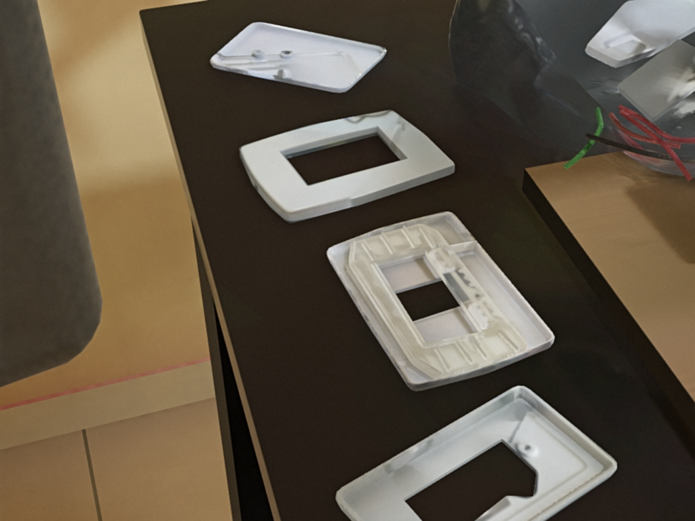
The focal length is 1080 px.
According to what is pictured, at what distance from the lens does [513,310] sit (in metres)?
0.58

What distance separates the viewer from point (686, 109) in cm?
72.4

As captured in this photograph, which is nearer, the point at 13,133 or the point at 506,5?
the point at 13,133

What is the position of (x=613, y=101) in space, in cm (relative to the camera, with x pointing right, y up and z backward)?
(18.2, 10.9, -73.9)

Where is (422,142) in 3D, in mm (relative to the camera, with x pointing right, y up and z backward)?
(48, 76, -693)

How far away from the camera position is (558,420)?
0.51m

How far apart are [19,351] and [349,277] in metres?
0.29

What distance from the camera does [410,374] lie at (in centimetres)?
54.5

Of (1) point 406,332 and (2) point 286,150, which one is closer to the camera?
(1) point 406,332

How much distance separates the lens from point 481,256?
611mm

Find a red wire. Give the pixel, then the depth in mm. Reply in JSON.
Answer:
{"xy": [624, 109], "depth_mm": 654}

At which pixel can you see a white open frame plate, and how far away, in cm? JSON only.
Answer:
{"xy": [313, 201], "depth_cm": 64.8}

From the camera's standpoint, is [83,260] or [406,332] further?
[406,332]

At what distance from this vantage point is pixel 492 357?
1.794 ft

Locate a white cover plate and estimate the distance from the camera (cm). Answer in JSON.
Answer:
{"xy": [581, 459], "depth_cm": 50.1}

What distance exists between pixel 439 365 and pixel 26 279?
0.27m

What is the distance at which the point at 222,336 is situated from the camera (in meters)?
1.02

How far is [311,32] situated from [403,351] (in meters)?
0.34

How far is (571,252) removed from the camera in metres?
0.61

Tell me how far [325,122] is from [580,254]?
203 millimetres

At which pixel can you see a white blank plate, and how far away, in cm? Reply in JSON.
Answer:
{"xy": [277, 43], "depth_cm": 80.8}
